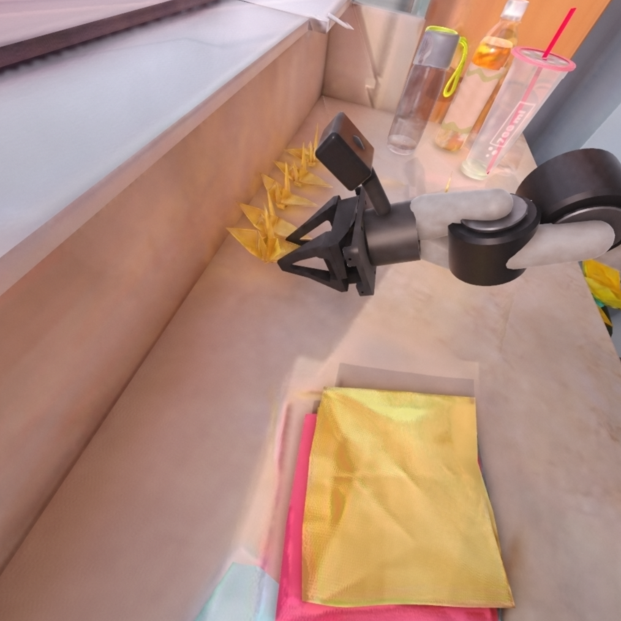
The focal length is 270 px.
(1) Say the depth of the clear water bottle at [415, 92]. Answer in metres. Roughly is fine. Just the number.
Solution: 0.48
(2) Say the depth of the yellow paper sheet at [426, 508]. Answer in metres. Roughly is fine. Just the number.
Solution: 0.22
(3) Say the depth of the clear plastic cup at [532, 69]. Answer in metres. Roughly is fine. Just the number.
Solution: 0.40
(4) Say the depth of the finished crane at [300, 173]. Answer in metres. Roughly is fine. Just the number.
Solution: 0.45
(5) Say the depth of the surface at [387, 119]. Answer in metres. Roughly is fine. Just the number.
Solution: 0.66
